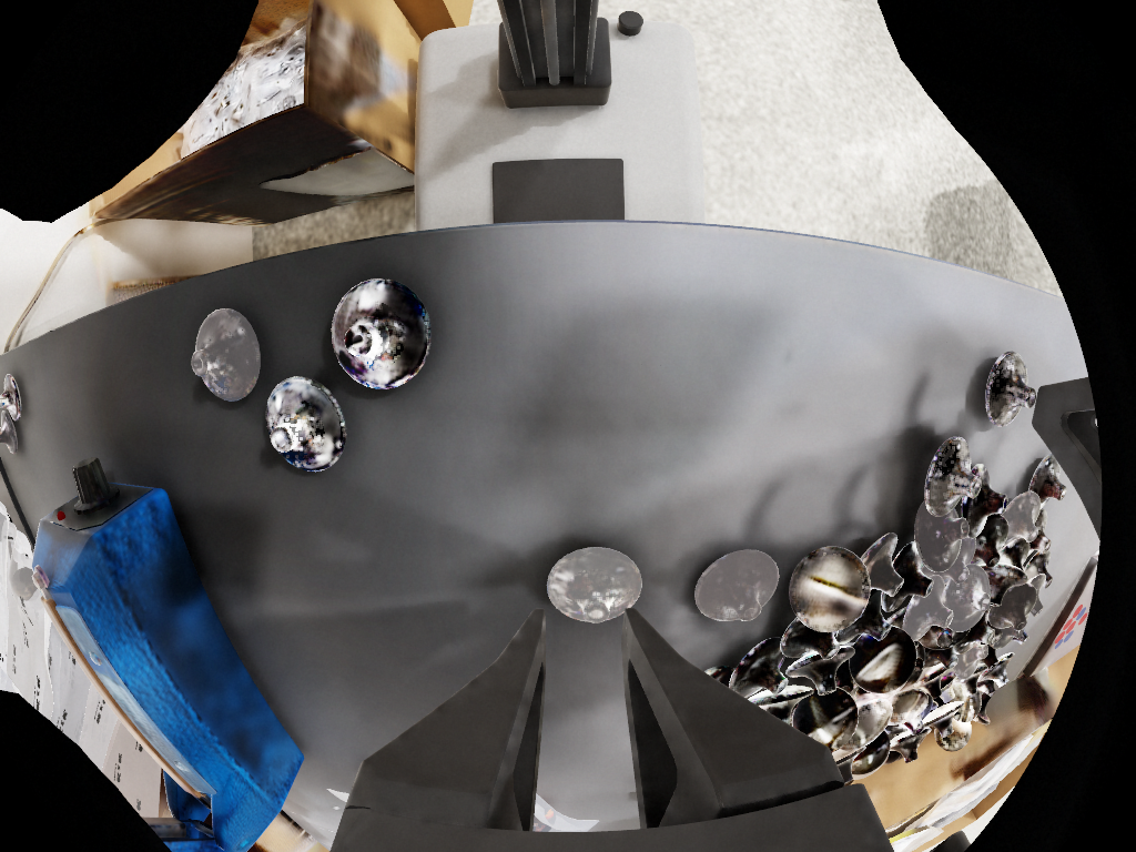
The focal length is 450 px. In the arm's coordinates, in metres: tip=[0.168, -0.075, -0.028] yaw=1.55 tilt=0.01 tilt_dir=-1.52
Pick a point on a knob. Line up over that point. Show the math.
Knob: at (581, 572)
Going straight down, the gripper lands at: (583, 612)
Gap right in the image ≈ 0.000 m
Gap up in the image ≈ 0.007 m
Image right, in the arm's axes = (cos(yaw), sin(yaw)) = (cos(1.55), sin(1.55)) = (0.021, 1.000)
Image up, in the arm's axes = (-sin(yaw), cos(yaw)) = (-1.000, 0.021)
Move = gap right × image right + gap up × image up = 0.000 × (0.021, 1.000) + 0.007 × (-1.000, 0.021) = (-0.007, 0.000) m
New position = tip + move = (0.168, -0.075) + (-0.007, 0.000) = (0.161, -0.075) m
Length of the move = √((-0.007)² + 0.000²) = 0.007 m
Lined up already (within 0.02 m)? 0.007 < 0.02, so yes
